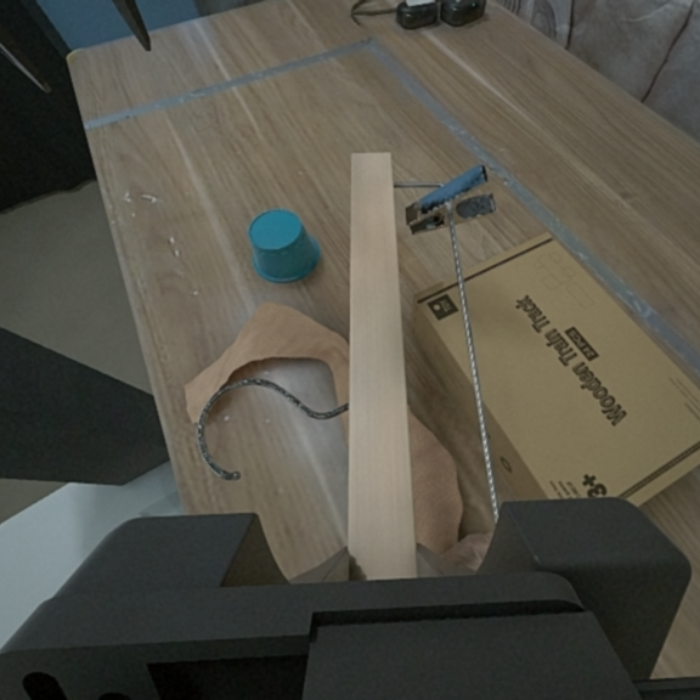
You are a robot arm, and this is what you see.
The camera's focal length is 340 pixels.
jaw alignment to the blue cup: left by 101 millimetres / up by 115 millimetres
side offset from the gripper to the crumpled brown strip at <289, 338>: left by 83 millimetres
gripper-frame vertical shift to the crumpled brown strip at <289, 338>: up by 30 millimetres
